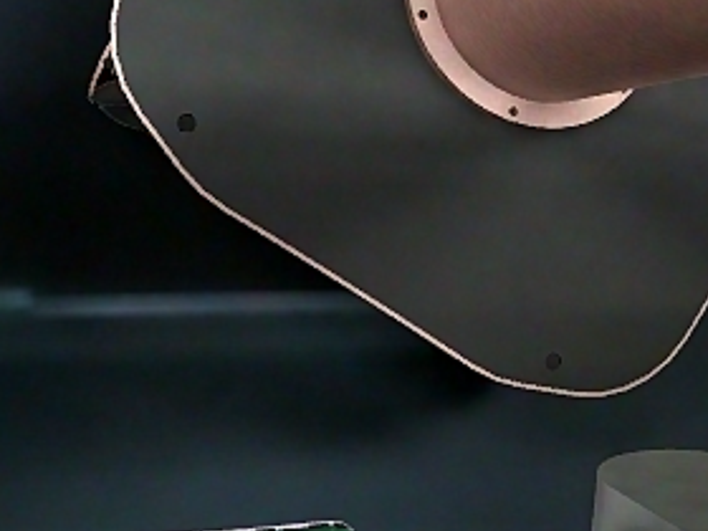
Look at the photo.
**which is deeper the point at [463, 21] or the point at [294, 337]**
The point at [294, 337]

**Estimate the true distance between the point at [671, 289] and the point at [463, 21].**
0.259 m

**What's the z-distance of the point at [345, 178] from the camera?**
0.560 m

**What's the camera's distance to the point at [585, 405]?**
0.887 m

